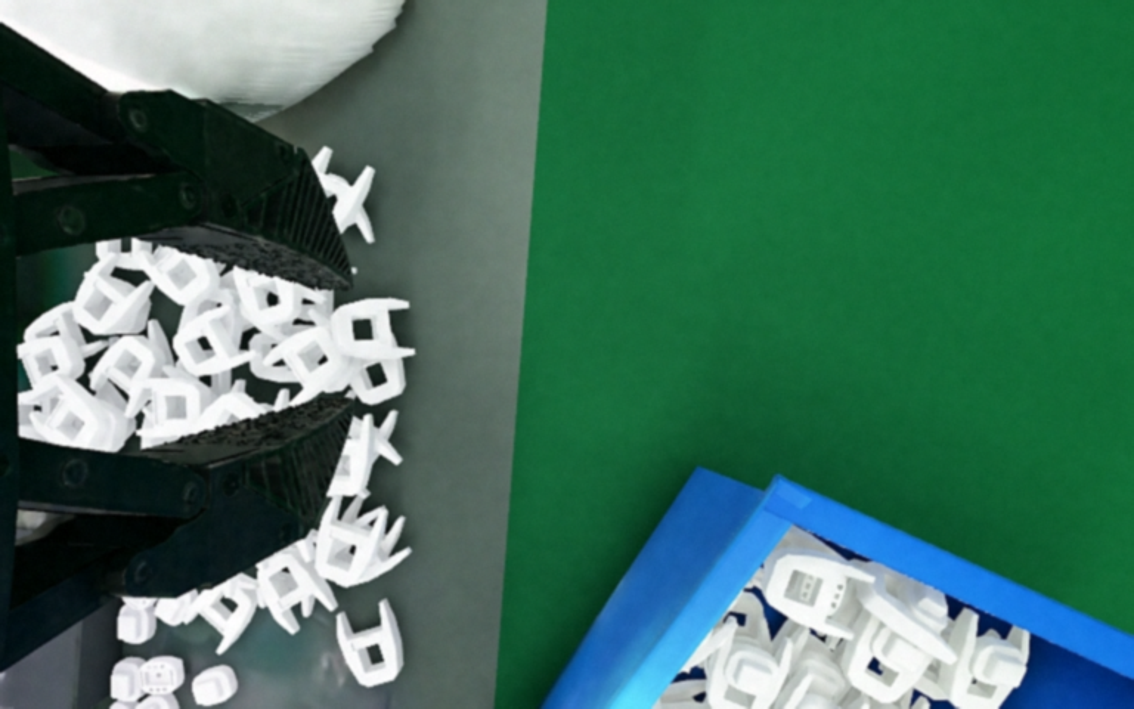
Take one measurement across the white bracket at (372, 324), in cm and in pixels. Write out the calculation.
Physical size ≈ 2.3 cm
Edges: (372, 298), (372, 358)
Apparent size = 358 − 298 = 60 px
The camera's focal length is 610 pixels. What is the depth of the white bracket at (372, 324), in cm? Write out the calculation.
Depth = focal length × physical size / apparent size = 610 × 2.3 / 60 = 23.4 cm
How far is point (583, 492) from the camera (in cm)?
24.0
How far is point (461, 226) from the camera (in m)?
0.24
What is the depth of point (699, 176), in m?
0.23
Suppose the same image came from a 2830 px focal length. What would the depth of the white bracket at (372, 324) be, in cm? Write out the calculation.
Depth = focal length × physical size / apparent size = 2830 × 2.3 / 60 = 108.5 cm
